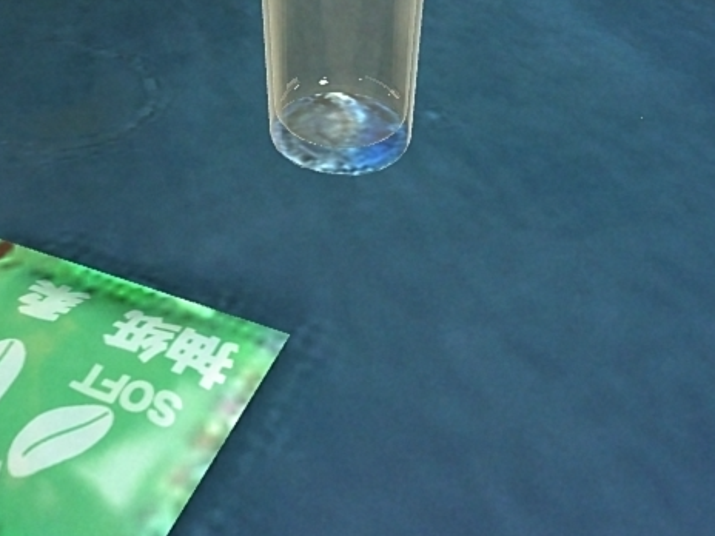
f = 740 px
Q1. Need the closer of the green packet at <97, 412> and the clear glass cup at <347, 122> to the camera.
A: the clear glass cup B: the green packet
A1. B: the green packet

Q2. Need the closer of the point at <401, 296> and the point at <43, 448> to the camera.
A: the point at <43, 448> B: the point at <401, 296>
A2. A: the point at <43, 448>

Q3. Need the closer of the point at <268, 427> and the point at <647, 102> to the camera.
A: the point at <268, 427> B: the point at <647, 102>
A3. A: the point at <268, 427>

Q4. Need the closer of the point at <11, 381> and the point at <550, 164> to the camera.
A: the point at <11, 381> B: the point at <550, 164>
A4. A: the point at <11, 381>

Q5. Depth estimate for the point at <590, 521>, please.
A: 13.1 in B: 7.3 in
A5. B: 7.3 in

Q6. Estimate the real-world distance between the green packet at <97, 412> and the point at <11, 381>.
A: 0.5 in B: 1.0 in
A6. B: 1.0 in

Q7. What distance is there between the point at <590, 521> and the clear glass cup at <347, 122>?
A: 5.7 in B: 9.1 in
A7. A: 5.7 in

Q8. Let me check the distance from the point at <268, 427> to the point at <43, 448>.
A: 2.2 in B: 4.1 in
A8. A: 2.2 in

